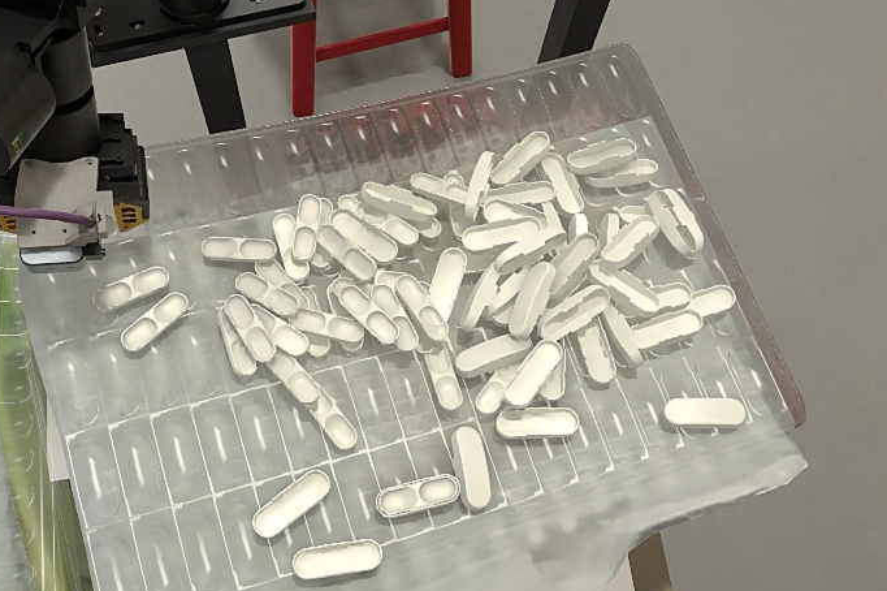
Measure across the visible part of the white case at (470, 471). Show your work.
Real span ~ 6.8 cm
Edges: (464, 427), (477, 510)
Span in the image = sqrt((477 - 464)**2 + (510 - 427)**2) = 84 px
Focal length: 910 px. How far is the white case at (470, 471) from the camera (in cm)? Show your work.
Depth = focal length * real span / span in the image = 910 * 6.8 / 84 = 73.7 cm
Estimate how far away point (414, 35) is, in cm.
143.7
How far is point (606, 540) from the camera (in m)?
0.739
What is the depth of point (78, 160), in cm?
64.7
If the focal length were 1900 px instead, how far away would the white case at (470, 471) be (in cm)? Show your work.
Depth = focal length * real span / span in the image = 1900 * 6.8 / 84 = 153.8 cm
